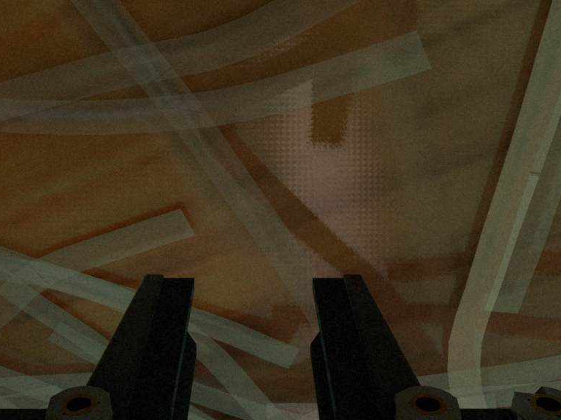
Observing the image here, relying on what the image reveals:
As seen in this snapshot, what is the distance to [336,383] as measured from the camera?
0.444ft

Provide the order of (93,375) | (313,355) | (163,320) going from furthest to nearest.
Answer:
(313,355), (163,320), (93,375)

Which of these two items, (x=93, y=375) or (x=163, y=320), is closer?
(x=93, y=375)

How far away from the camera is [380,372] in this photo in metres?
0.138

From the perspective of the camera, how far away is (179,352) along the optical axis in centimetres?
14.5

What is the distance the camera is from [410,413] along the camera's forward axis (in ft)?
0.387

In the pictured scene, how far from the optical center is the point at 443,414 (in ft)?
0.386

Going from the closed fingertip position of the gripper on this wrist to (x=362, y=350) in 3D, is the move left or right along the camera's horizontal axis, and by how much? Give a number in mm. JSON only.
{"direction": "right", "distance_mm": 23}

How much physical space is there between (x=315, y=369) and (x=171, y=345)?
1.62 inches

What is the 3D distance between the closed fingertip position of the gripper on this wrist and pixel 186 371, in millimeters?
22

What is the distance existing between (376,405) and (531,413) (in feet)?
0.084

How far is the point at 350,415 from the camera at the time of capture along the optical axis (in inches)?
5.09

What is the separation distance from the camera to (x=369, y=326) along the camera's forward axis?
15.4cm

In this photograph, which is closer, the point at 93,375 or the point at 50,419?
the point at 50,419

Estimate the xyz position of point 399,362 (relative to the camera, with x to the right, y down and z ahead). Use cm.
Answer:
(2.3, 3.0, 14.1)

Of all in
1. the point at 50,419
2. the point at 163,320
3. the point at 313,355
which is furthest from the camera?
the point at 313,355

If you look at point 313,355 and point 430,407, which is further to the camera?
point 313,355

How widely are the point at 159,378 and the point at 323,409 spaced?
0.132 feet

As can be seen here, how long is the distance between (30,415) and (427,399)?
6.7cm

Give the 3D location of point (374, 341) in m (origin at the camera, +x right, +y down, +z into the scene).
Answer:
(0.019, 0.027, 0.148)

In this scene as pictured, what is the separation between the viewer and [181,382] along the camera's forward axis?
162mm

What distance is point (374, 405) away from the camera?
12.9cm

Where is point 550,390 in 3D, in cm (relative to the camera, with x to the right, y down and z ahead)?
(4.6, 3.1, 12.5)

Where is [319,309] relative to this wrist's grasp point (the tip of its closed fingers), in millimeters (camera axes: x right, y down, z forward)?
(15, -5, -18)
